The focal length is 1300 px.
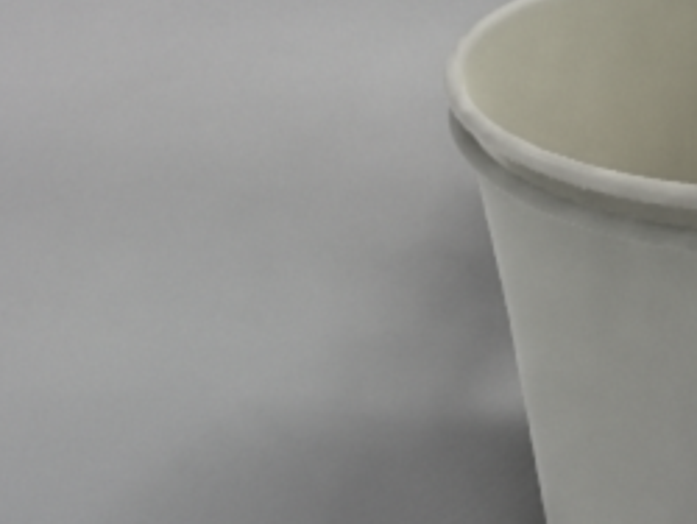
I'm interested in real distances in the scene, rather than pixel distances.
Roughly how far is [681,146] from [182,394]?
0.363 ft

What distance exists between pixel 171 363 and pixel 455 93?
0.126 m

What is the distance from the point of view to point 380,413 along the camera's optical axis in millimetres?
249

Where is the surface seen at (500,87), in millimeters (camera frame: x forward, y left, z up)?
(186, -22, 25)

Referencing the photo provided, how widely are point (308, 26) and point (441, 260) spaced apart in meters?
0.160

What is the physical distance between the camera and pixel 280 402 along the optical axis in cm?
25.5

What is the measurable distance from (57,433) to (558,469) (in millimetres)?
111

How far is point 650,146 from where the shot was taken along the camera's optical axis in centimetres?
20.7

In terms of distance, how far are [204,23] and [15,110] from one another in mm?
80

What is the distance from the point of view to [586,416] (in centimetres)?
16.9

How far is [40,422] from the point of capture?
0.256m

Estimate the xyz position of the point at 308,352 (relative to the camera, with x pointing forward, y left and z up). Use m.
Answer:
(0.269, 0.008, -0.019)

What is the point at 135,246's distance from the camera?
0.314 meters

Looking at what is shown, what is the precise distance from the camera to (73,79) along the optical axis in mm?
410

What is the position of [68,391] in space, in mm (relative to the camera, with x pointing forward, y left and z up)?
(265, 57, -27)

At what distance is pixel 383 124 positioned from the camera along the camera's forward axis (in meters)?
0.360

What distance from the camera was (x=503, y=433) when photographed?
0.241 m
